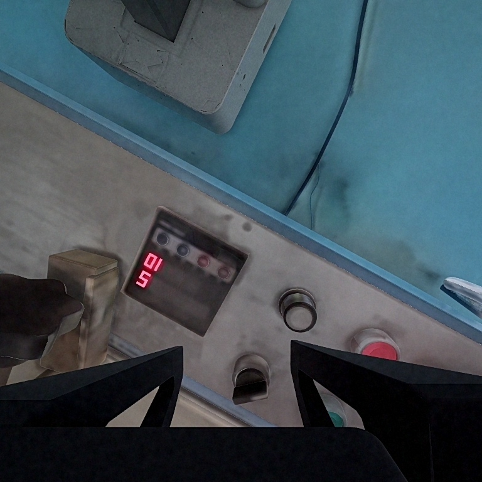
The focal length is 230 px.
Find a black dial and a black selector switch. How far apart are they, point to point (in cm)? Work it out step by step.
Black dial: at (292, 315), depth ≈ 15.1 cm
Black selector switch: at (253, 380), depth ≈ 16.6 cm
Difference across the image ≈ 5.8 cm
Depth difference = 16.6 − 15.1 = 1.5 cm
Distance = √(difference across the image² + depth difference²) = √(5.8² + 1.5²) = 6.0 cm
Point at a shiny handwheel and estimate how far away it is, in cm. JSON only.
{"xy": [466, 291], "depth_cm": 27.8}
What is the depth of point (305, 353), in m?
0.083
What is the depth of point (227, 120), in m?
0.728
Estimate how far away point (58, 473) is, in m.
0.027
